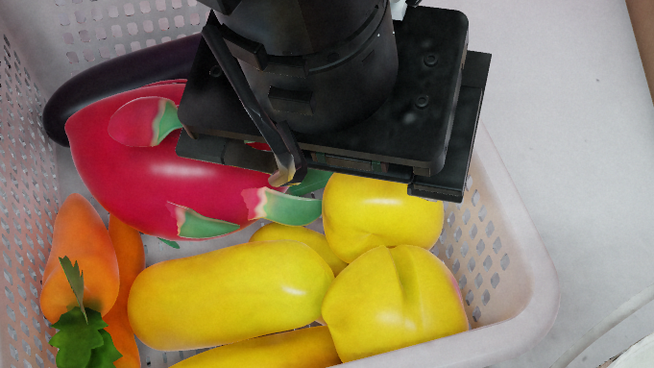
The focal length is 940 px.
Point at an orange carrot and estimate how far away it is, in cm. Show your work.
Pixel: (77, 274)
Opposite edges: (42, 282), (118, 279)
Apparent span = √((118 − 42)² + (282 − 279)²) = 76 px
True span ≈ 3.7 cm
Depth = focal length × true span ÷ apparent span = 940 × 3.7 ÷ 76 = 45.8 cm
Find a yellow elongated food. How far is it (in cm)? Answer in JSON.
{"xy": [294, 296], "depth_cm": 45.4}
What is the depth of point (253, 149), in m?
0.41
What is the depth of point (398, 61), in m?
0.35
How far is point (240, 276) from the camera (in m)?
0.46
